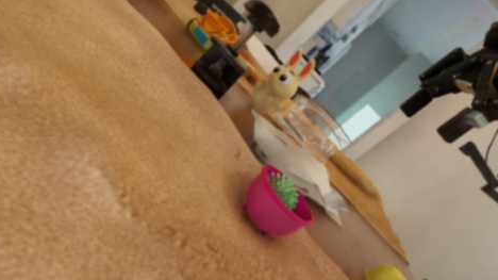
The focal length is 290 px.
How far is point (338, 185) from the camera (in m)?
0.626
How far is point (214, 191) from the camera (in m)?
0.210
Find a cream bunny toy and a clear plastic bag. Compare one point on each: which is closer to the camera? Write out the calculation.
Cream bunny toy: pixel (285, 81), depth: about 49.5 cm
Clear plastic bag: pixel (313, 130), depth: about 56.2 cm
Comparison: 49.5 < 56.2
Closer: cream bunny toy
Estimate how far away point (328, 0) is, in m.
1.984
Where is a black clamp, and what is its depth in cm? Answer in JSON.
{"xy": [221, 65], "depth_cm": 29.8}
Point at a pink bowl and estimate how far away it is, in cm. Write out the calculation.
Pixel: (258, 209)
Edges: (254, 177), (294, 232)
Size in pixels = sqrt((294 - 254)^2 + (232 - 177)^2) = 68 px
True size: about 5.2 cm
Distance = focal length * true size / size in pixels = 290 * 5.2 / 68 = 22.2 cm
